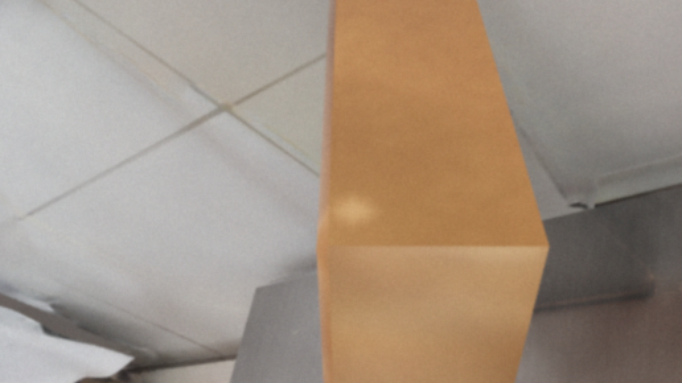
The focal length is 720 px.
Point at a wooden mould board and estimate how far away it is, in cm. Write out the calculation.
Position in the image: (448, 145)
Edges: (318, 290), (537, 290)
Span in the image = 537 - 318 = 219 px
Actual span ≈ 2.0 cm
Depth = focal length × actual span / span in the image = 720 × 2.0 / 219 = 6.6 cm
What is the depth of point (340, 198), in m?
0.065
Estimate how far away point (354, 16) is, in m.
0.092
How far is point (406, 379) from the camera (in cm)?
7.4
